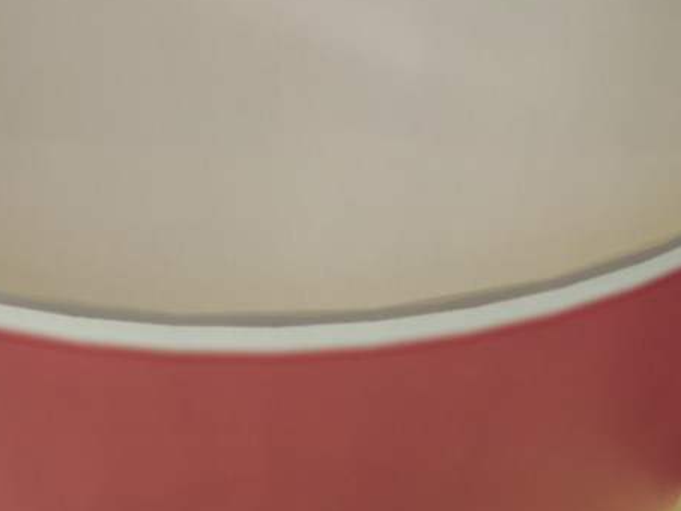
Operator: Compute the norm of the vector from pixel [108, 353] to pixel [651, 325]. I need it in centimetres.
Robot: 1.9 cm.
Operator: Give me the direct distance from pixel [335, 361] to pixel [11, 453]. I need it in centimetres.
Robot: 1.3 cm.
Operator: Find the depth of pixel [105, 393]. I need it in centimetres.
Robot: 3.5 cm.
